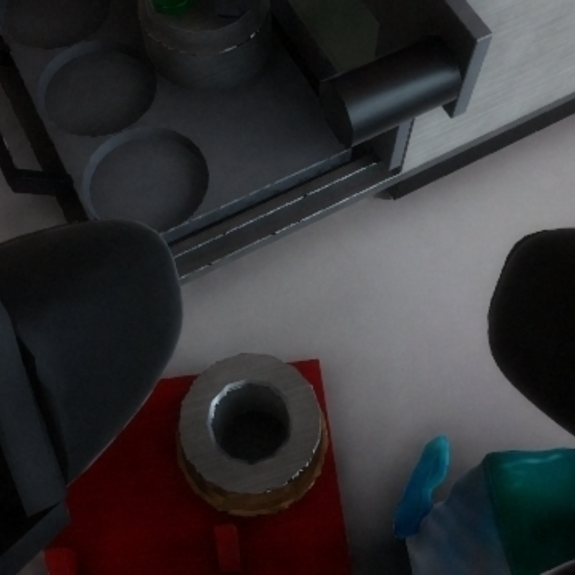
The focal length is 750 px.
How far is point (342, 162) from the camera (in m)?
0.266
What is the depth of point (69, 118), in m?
0.270
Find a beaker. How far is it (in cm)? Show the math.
Pixel: (273, 406)
Edges: (179, 424), (320, 424)
Size in pixels = 320 - 179 = 141 px
True size ~ 4.0 cm
Distance from the camera = focal length * true size / size in pixels = 750 * 4.0 / 141 = 21.3 cm
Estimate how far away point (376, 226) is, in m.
0.286
